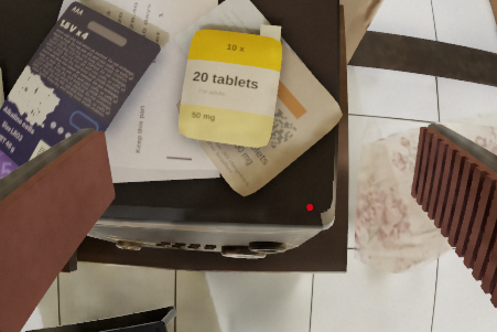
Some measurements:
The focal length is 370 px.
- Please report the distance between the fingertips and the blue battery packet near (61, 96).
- That's about 17.5 centimetres.
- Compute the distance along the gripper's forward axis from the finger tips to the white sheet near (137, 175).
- The white sheet near (137, 175) is 10.4 centimetres ahead.
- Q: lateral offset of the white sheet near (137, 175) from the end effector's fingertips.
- Something like 7.8 centimetres left.
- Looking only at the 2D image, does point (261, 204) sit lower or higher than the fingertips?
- Point (261, 204) is lower in the 2D image.
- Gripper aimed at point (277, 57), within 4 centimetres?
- Yes
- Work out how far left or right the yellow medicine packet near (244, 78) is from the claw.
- About 1.1 centimetres left, I think.
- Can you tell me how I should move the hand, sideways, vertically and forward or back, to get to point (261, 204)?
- 0.0 centimetres left, 6.9 centimetres down and 9.7 centimetres forward from the fingertips.
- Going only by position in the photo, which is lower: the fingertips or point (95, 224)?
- Point (95, 224) is lower in the photo.
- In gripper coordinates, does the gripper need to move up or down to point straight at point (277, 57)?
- To aim directly at point (277, 57), the end effector must shift, in its own frame, up.
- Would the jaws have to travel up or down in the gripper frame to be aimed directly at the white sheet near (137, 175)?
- For pointing at the white sheet near (137, 175), the required vertical shift in the tool frame is down.
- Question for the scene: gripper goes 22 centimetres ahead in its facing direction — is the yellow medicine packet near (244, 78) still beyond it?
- No
